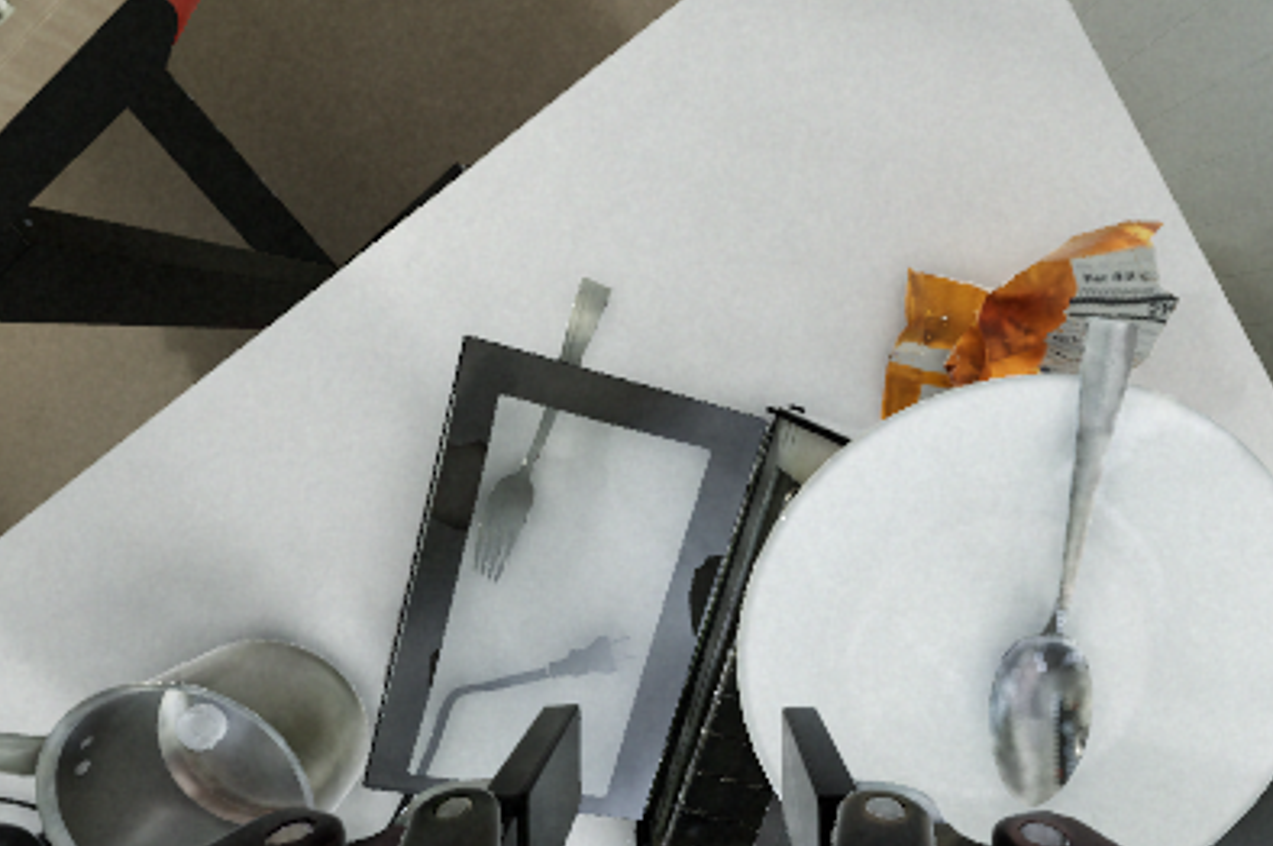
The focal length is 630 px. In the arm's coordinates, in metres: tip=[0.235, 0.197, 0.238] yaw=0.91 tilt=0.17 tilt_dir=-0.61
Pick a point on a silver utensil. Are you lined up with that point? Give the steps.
Silver utensil: at (1035, 737)
Where the gripper would land: (692, 495)
Offset right in the image ~ 0.110 m
Offset up in the image ~ -0.039 m
Image right, in the arm's axes = (cos(yaw), sin(yaw)) = (cos(0.91), sin(0.91)) = (0.614, 0.790)
Image up, in the arm's axes = (-sin(yaw), cos(yaw)) = (-0.790, 0.614)
Move = offset right * image right + offset up * image up = 0.110 * (0.614, 0.790) + (-0.039) * (-0.790, 0.614) = (0.098, 0.063) m
Goal = tip + move = (0.235, 0.197) + (0.098, 0.063) = (0.333, 0.260) m
Distance to move = sqrt(0.098**2 + 0.063**2) = 0.117 m
Lined up (within 0.02 m)? 0.117 >= 0.02, so no
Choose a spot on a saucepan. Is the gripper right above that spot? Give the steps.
Saucepan: at (289, 737)
Where the gripper would land: (692, 495)
Offset right in the image ~ -0.229 m
Offset up in the image ~ -0.130 m
Image right, in the arm's axes = (cos(yaw), sin(yaw)) = (cos(0.91), sin(0.91)) = (0.614, 0.790)
Image up, in the arm's axes = (-sin(yaw), cos(yaw)) = (-0.790, 0.614)
Move = offset right * image right + offset up * image up = -0.229 * (0.614, 0.790) + (-0.130) * (-0.790, 0.614) = (-0.038, -0.261) m
Goal = tip + move = (0.235, 0.197) + (-0.038, -0.261) = (0.197, -0.064) m
Distance to move = sqrt((-0.038)**2 + (-0.261)**2) = 0.264 m
Lined up (within 0.02 m)? 0.264 >= 0.02, so no
